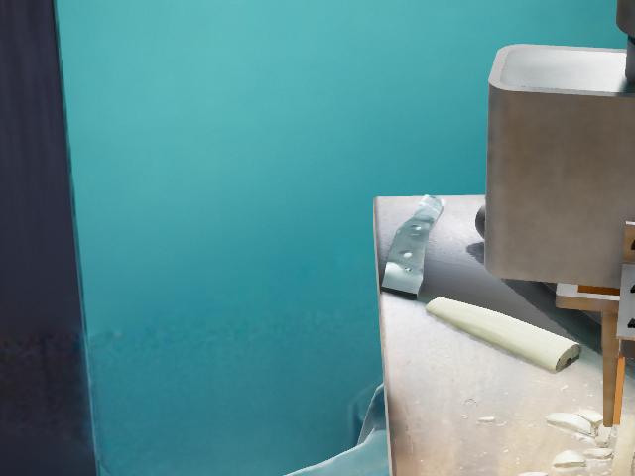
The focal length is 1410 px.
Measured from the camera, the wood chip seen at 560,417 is 693 mm away.
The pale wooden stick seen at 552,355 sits 738 mm from the camera.
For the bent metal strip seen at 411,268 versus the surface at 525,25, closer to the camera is the bent metal strip seen at 411,268.
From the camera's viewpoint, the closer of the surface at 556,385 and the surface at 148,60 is the surface at 556,385.
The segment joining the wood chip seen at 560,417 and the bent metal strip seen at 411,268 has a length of 169 mm.
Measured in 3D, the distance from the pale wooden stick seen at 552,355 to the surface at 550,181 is 216 mm.
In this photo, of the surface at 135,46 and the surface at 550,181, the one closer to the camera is the surface at 550,181.
